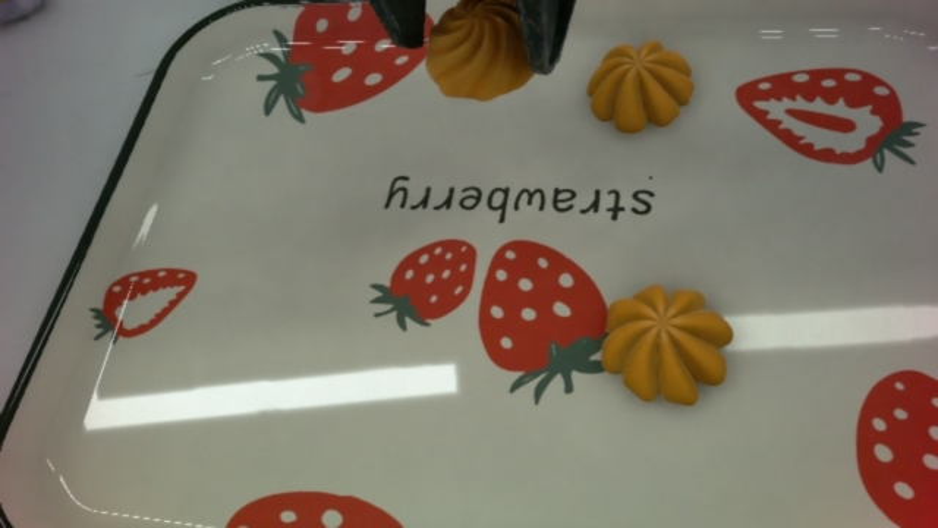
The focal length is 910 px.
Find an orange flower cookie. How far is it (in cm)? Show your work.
Pixel: (667, 326)
Edges: (609, 335), (723, 355)
Apparent span = √((723 - 609)² + (355 - 335)²) = 116 px
Physical span ≈ 3.8 cm
Depth = focal length · physical span / apparent span = 910 · 3.8 / 116 = 29.8 cm
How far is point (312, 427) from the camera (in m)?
0.330
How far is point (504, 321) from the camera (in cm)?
33.5
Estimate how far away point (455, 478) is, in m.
0.308
